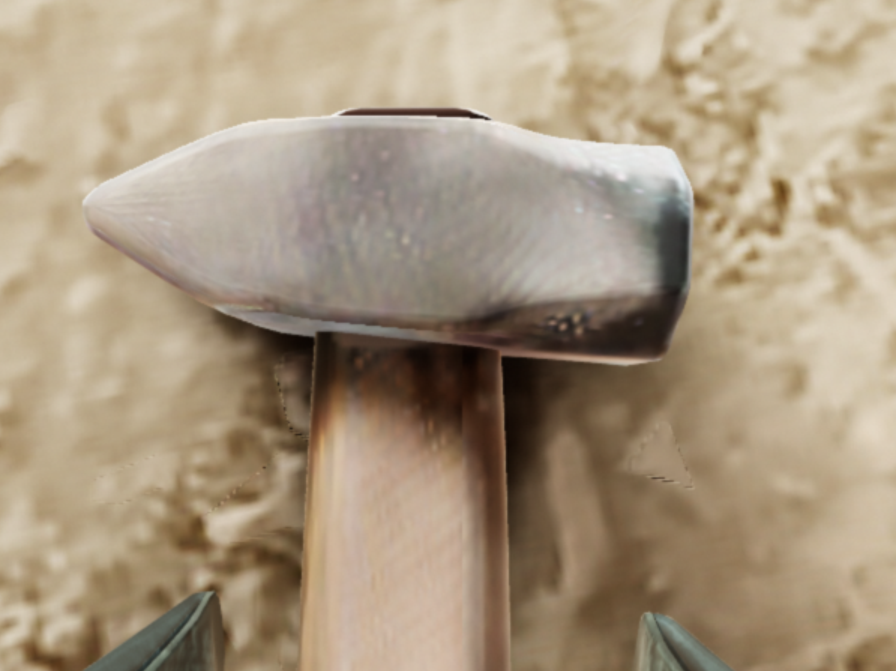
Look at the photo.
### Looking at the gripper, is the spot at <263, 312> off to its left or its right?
The answer is left.

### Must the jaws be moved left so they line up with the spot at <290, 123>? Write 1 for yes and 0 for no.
1

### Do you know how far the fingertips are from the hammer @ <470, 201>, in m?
I estimate 0.059 m.

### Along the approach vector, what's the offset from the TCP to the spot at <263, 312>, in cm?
About 0.7 cm.

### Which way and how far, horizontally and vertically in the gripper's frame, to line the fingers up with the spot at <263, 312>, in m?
It's 0.020 m left and 0.044 m up.

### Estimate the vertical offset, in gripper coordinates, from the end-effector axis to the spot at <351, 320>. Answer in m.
Shift 0.044 m up.

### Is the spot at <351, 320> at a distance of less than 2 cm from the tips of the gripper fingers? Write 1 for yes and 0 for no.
0

